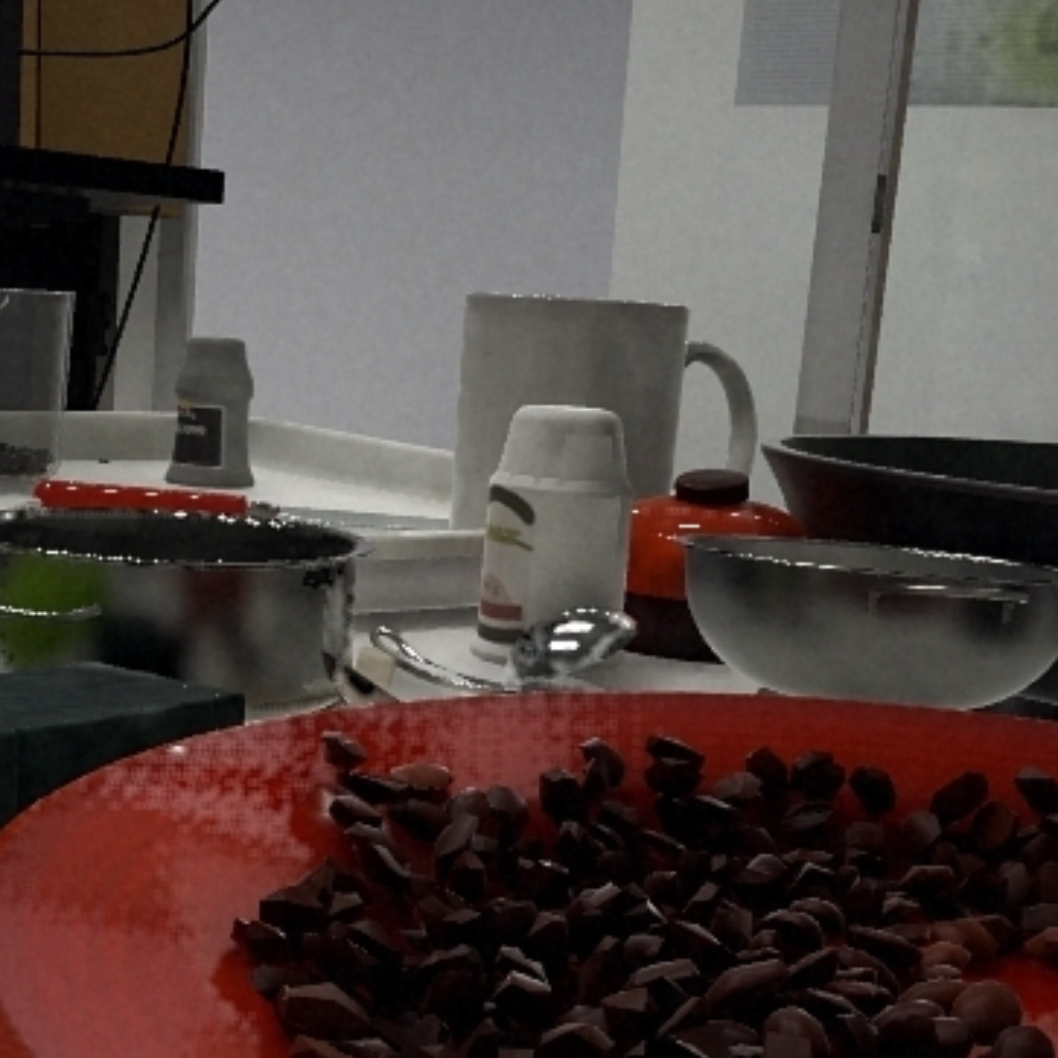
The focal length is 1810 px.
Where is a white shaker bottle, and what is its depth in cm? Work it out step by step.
Location: (555, 496)
Edge pixels: (487, 529), (629, 547)
Apparent size = √((629 − 487)² + (547 − 529)²) = 143 px
Physical size ≈ 3.9 cm
Distance from the camera = focal length × physical size ÷ apparent size = 1810 × 3.9 ÷ 143 = 49.4 cm
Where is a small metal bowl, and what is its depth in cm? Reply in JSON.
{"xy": [960, 657], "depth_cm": 39.3}
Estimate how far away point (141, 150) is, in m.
2.633
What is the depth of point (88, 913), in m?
0.212
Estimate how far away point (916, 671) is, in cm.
39.5
